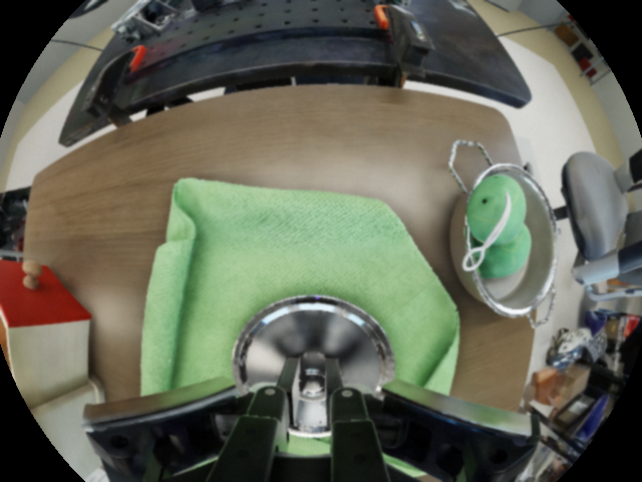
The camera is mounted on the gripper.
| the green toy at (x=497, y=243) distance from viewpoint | 96 millimeters |
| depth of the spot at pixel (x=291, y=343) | 121 millimeters |
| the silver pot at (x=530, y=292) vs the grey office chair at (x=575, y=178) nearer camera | The silver pot |
